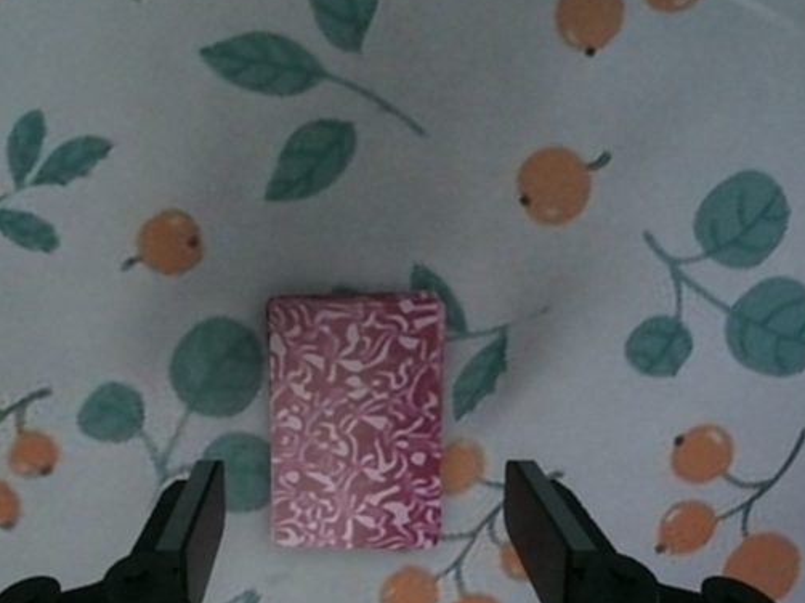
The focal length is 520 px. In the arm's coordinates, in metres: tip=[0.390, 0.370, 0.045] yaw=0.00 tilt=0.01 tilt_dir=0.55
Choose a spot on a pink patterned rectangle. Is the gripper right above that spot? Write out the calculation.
Pink patterned rectangle: pixel (360, 419)
Where the gripper would land: (358, 440)
Error right in the picture ~ 0.000 m
Error up in the picture ~ 0.008 m
Picture right, in the arm's axes = (cos(yaw), sin(yaw)) = (cos(0.00), sin(0.00)) = (1.000, 0.000)
Picture up, in the arm's axes = (-sin(yaw), cos(yaw)) = (0.000, 1.000)
Move = error right * picture right + error up * picture up = 0.000 * (1.000, 0.000) + 0.008 * (0.000, 1.000) = (0.000, 0.008) m
Goal = tip + move = (0.390, 0.370) + (0.000, 0.008) = (0.390, 0.378) m
Length of the move = sqrt(0.000**2 + 0.008**2) = 0.008 m
Lined up (within 0.02 m)? 0.008 < 0.02, so yes
